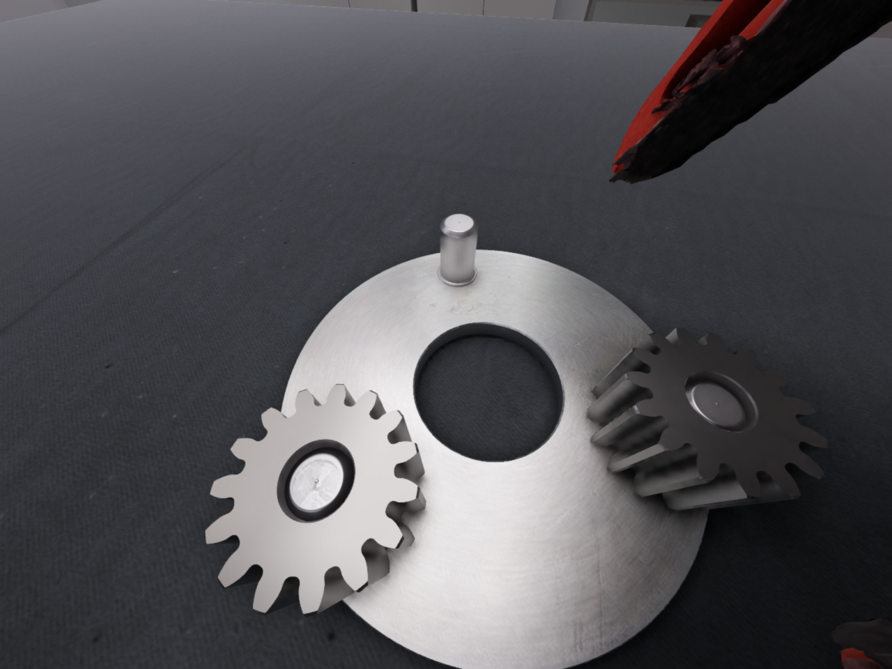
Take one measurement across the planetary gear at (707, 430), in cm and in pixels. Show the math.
True span: about 4.0 cm
Edges: (697, 341), (716, 507)
Span in pixels = sqrt((716 - 697)^2 + (507 - 341)^2) = 167 px
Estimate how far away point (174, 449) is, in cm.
9.8
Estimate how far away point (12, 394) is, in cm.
10.8
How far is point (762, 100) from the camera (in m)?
0.05
